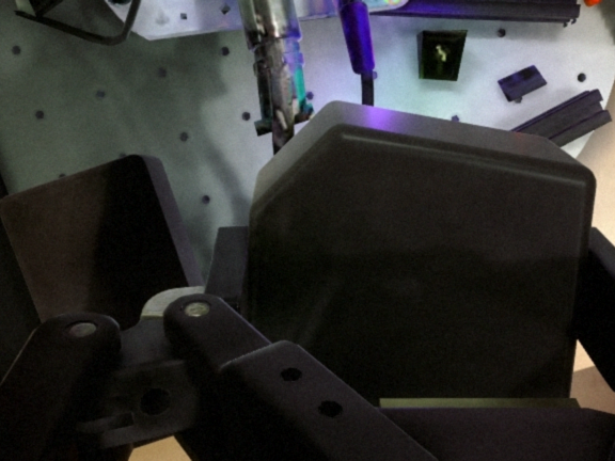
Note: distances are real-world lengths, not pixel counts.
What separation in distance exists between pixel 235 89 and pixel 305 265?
0.281m

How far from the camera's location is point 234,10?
357 millimetres

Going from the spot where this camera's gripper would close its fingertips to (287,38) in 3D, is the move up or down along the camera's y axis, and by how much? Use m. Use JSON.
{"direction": "up", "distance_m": 0.092}

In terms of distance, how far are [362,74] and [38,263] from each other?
16.9 cm

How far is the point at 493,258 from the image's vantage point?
5.68 inches

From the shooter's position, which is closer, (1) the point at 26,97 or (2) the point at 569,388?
(2) the point at 569,388

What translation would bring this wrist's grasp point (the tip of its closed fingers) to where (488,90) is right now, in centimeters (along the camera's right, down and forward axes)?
(8.6, -9.0, 23.2)

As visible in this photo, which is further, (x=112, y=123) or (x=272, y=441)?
(x=112, y=123)

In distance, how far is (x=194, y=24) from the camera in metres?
0.358

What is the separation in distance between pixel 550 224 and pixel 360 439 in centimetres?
7.9

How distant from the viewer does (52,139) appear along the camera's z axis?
0.410 metres

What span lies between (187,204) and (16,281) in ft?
0.383

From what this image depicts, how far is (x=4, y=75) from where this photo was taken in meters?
0.405

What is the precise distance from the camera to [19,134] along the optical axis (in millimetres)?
410

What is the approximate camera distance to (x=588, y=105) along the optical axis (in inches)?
15.04

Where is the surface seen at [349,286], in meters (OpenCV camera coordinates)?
(0.009, 0.012, 0.146)

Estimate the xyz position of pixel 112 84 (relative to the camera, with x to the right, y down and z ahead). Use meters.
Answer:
(-0.118, -0.088, 0.405)

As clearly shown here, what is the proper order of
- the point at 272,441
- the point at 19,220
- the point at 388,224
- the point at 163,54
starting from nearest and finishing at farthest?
1. the point at 272,441
2. the point at 388,224
3. the point at 19,220
4. the point at 163,54

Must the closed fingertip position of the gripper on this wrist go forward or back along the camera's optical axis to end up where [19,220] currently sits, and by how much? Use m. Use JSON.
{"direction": "forward", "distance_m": 0.102}

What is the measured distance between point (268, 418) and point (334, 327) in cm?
6.3

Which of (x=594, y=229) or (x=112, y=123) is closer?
(x=594, y=229)

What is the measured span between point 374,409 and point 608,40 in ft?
1.255

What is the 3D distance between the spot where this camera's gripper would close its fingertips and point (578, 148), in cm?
28.2

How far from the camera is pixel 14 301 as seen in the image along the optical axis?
0.419 m

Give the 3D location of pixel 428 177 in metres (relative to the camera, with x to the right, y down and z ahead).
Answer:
(0.025, -0.011, 0.137)

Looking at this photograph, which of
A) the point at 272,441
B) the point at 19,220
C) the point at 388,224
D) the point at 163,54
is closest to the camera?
the point at 272,441

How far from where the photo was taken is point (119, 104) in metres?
0.407
